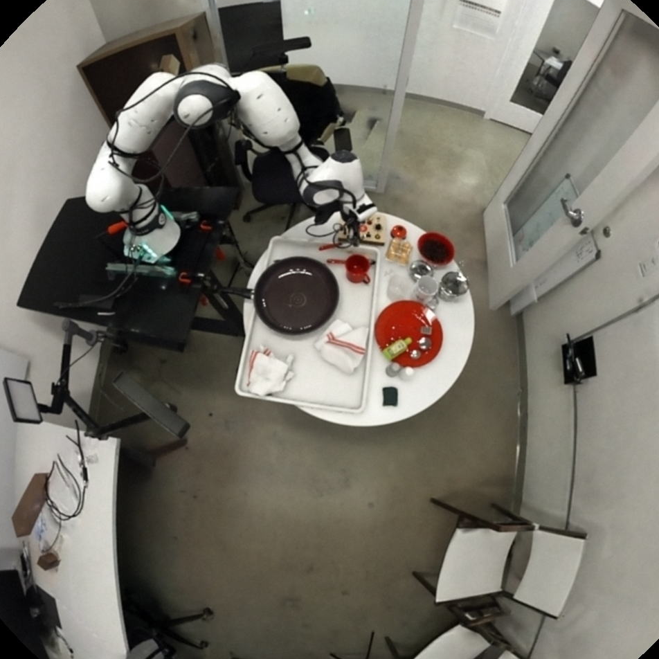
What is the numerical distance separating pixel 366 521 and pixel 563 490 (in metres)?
1.119

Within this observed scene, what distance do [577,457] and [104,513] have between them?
85.11 inches

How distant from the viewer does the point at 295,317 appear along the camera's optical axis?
3.632 feet

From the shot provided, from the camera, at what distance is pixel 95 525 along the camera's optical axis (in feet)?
2.703

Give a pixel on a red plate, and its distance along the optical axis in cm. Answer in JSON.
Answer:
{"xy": [417, 315], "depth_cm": 111.7}

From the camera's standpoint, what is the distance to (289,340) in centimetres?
108.4

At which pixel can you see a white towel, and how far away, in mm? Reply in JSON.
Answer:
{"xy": [350, 343], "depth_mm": 1056}

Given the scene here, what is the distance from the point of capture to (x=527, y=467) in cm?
147.1

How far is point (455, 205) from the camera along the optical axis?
87.60 inches

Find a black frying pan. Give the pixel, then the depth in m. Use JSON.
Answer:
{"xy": [289, 286], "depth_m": 1.147}

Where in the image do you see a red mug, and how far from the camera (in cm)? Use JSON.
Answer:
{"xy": [352, 263], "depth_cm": 115.6}

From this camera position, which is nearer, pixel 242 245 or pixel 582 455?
pixel 582 455

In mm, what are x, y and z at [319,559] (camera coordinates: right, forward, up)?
(-69, 1426, -1339)

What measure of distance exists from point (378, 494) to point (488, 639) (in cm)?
107.0

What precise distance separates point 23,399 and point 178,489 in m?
1.340

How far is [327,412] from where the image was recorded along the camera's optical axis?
3.313ft

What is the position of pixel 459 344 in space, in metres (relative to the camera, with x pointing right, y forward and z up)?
(0.493, 1.088, -0.056)

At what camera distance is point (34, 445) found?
90.9 centimetres

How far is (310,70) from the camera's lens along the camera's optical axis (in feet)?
4.046

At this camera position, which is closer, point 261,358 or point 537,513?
point 261,358

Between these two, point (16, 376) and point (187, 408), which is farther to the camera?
point (187, 408)
